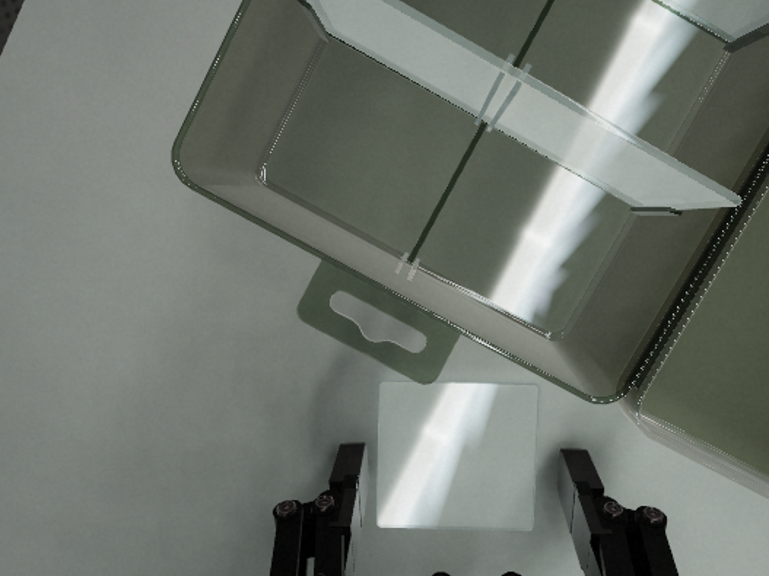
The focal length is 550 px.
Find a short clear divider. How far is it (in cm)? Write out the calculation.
Pixel: (479, 471)
Edges: (378, 453), (536, 457)
Span in the image = √((536 - 378)² + (457 - 453)²) = 158 px
Actual span ≈ 5.1 cm
Depth = focal length · actual span / span in the image = 550 · 5.1 / 158 = 17.8 cm
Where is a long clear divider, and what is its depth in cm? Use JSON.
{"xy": [444, 76], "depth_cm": 13.9}
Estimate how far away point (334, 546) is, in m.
0.134
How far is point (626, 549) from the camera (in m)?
0.135
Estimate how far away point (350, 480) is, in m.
0.155
